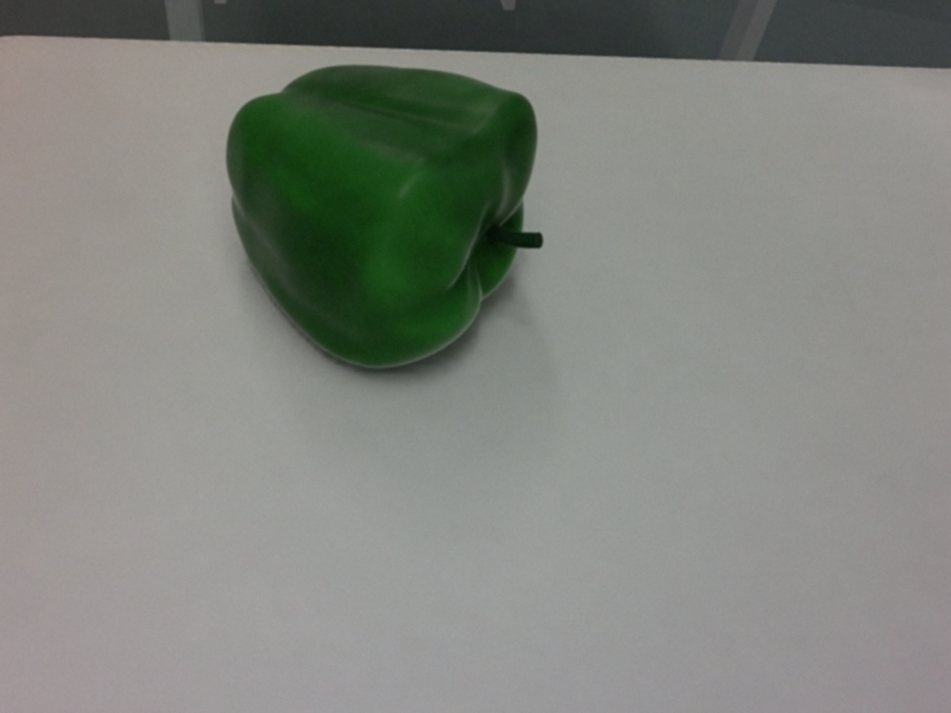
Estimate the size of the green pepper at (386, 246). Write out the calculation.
Real span ≈ 9.2 cm
Endpoints: (377, 65), (392, 366)
Apparent span = √((392 − 377)² + (366 − 65)²) = 301 px
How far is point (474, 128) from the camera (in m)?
0.251
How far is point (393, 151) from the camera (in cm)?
24.1
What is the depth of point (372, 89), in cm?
26.7
